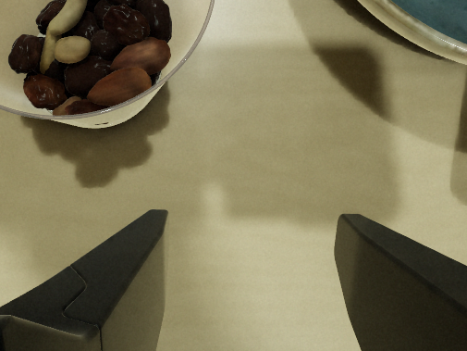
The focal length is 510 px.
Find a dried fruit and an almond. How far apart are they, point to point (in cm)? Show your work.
Dried fruit: at (121, 17), depth ≈ 18.3 cm
Almond: at (141, 57), depth ≈ 18.4 cm
Offset across the image ≈ 1.6 cm
Depth offset = 18.4 - 18.3 = 0.1 cm
Straight-line distance = √(offset across the image² + depth offset²) = √(1.6² + 0.1²) = 1.6 cm
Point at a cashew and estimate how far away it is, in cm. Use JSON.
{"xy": [79, 4], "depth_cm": 18.9}
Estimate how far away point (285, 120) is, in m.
0.211
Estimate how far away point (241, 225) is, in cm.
20.2
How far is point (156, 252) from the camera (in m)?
0.089
